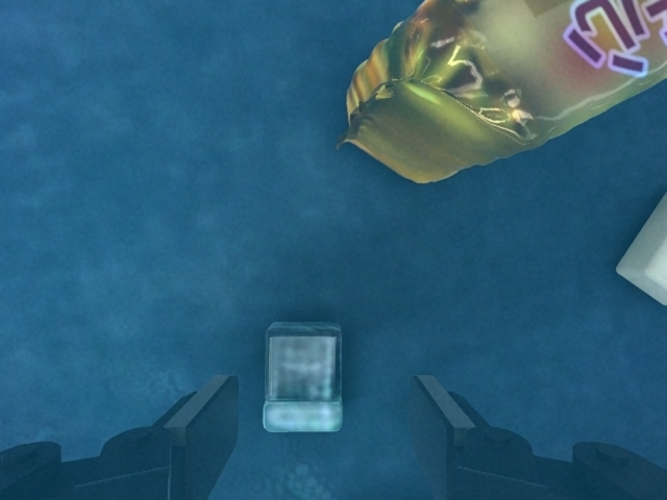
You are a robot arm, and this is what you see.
range to the surface at (646, 416): 14.7 cm
range to the surface at (2, 190): 14.0 cm
range to the surface at (509, 322): 14.6 cm
range to the surface at (121, 279): 14.1 cm
range to the surface at (94, 459): 7.4 cm
